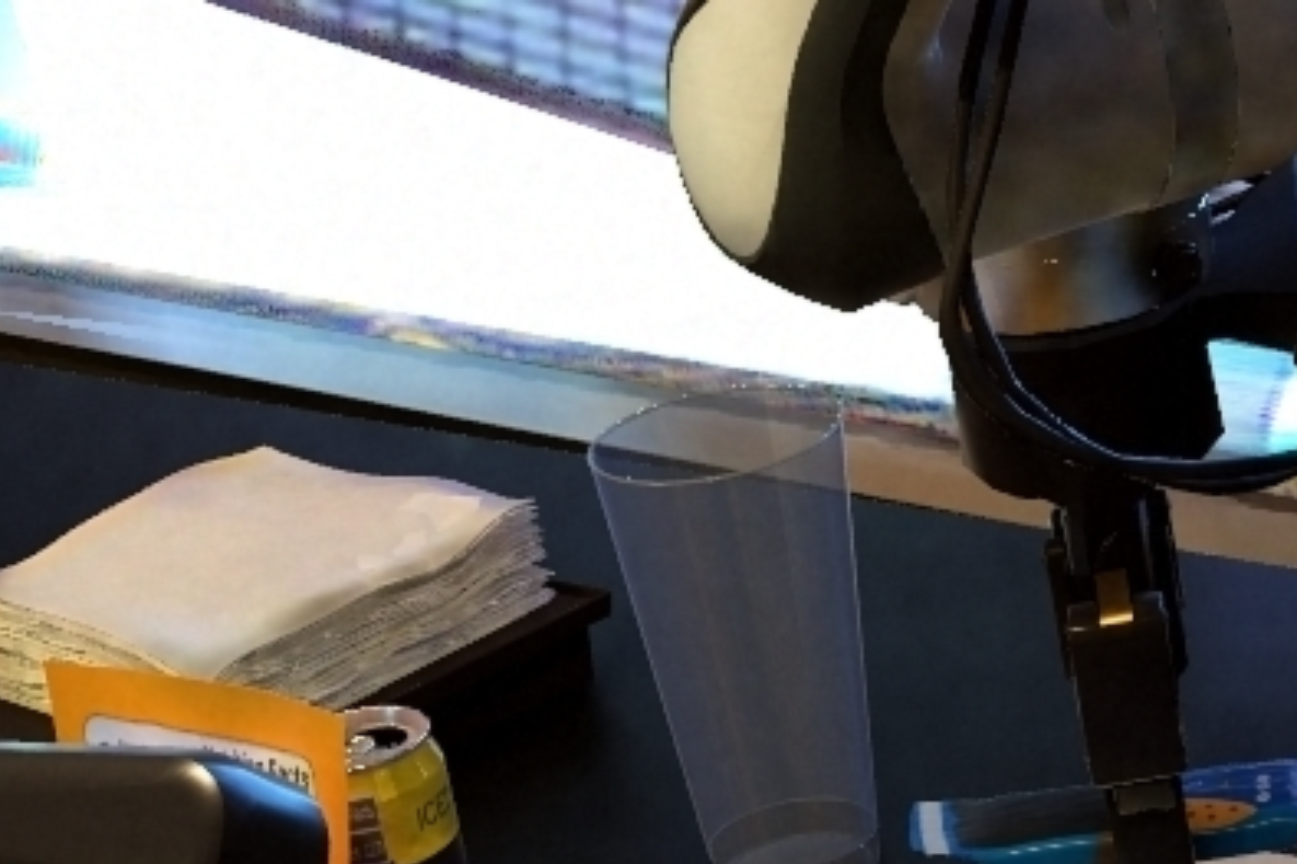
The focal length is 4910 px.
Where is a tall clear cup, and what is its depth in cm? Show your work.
Position in the image: (747, 504)
Edges: (646, 656), (859, 637)
Apparent size = sqrt((859 - 646)^2 + (656 - 637)^2) = 214 px
Real size: about 7.7 cm
Depth = focal length * real size / apparent size = 4910 * 7.7 / 214 = 176.7 cm
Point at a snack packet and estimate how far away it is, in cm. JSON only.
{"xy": [1249, 822], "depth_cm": 145.4}
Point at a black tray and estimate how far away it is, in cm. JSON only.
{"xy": [546, 652], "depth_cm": 202.7}
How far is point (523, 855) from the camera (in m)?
1.895
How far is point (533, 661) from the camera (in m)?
2.025
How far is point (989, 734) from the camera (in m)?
1.914
